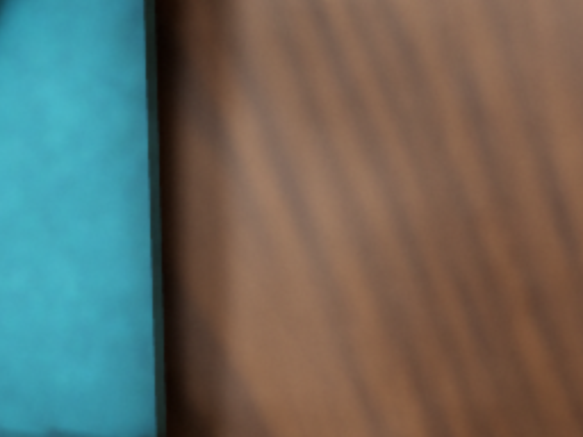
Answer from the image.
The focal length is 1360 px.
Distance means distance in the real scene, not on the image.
how far apart point column 329, row 388 and point column 433, row 119
About 3 cm

How far is point column 577, row 117 from where the picture was taken?
About 15 cm

What's the camera's distance to point column 383, row 260?
About 15 cm

what is distance of point column 433, row 119 to the camera
About 15 cm

How far does the camera sit from point column 276, row 3?
About 15 cm

Depth of point column 456, row 160 from the viewer?
About 15 cm

